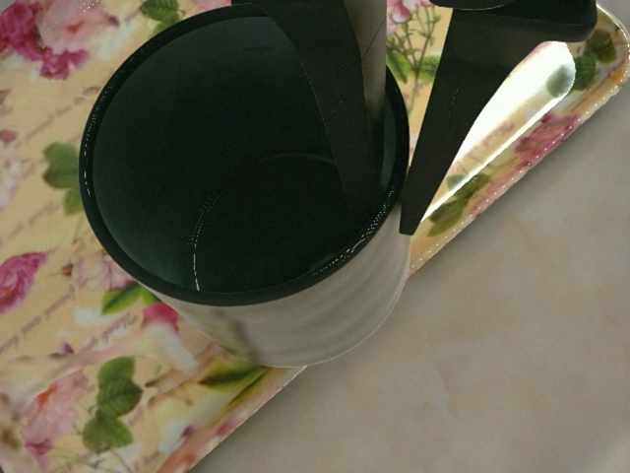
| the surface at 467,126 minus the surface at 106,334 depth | -147 millimetres. |
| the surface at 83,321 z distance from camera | 363 millimetres. |
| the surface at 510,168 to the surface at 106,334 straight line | 173 millimetres. |
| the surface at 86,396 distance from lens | 352 millimetres. |
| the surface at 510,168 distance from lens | 355 millimetres. |
